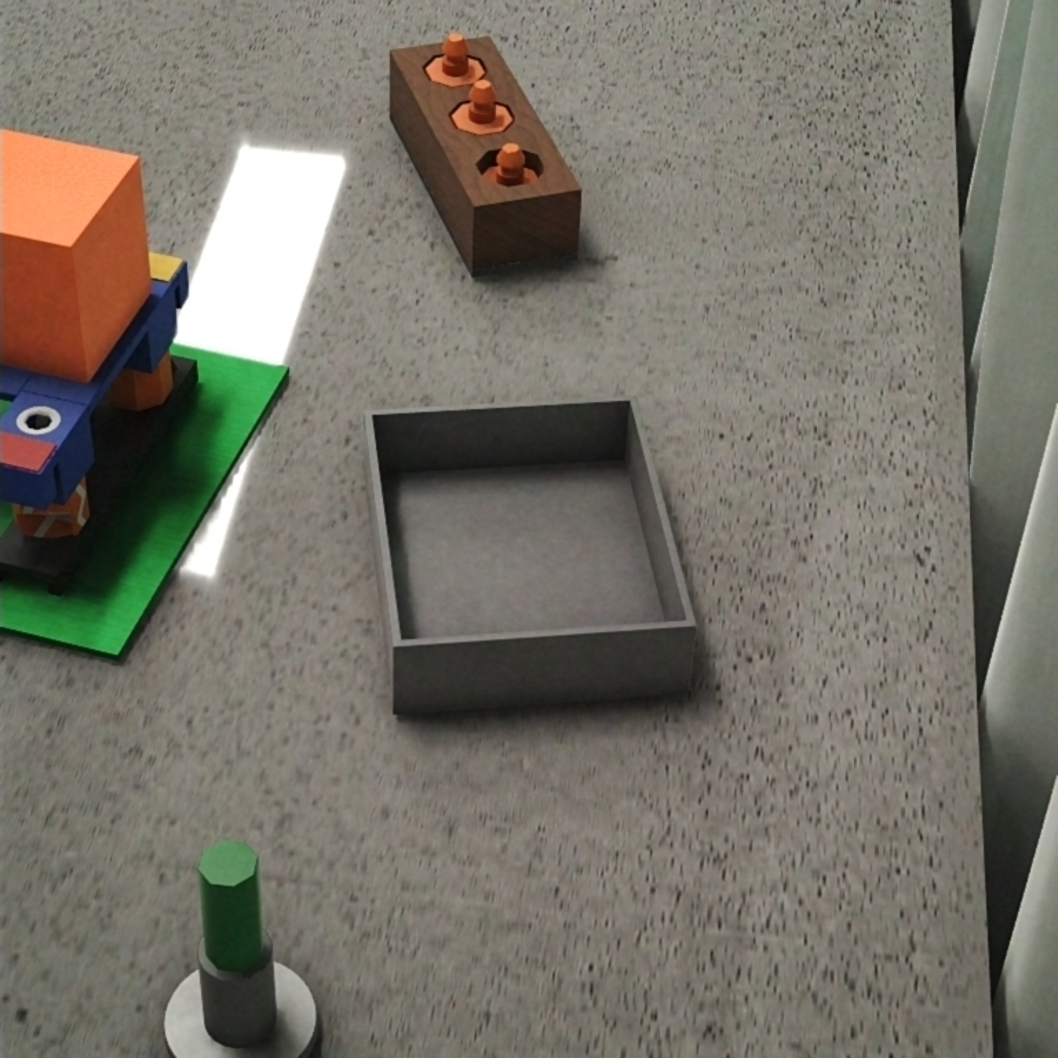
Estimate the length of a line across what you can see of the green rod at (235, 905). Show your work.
Actual size ≈ 1.7 cm
Opposite edges: (201, 908), (261, 904)
Apparent size = √((261 - 201)² + (908 - 904)²) = 60 px
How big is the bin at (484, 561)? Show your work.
Actual size ≈ 10.7 cm
Opposite edges: (374, 563), (674, 541)
Apparent size = √((674 - 374)² + (563 - 541)²) = 301 px
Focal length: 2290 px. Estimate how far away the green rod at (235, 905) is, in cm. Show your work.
Distance from the camera = focal length · actual size / apparent size = 2290 · 1.7 / 60 = 64.9 cm
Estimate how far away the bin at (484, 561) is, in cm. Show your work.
Distance from the camera = focal length · actual size / apparent size = 2290 · 10.7 / 301 = 81.4 cm
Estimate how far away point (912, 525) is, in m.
0.87
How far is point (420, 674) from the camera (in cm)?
77.9
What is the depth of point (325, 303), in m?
0.96
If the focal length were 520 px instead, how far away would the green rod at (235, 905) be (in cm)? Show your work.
Distance from the camera = focal length · actual size / apparent size = 520 · 1.7 / 60 = 14.7 cm
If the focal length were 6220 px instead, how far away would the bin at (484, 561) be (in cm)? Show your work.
Distance from the camera = focal length · actual size / apparent size = 6220 · 10.7 / 301 = 221.1 cm
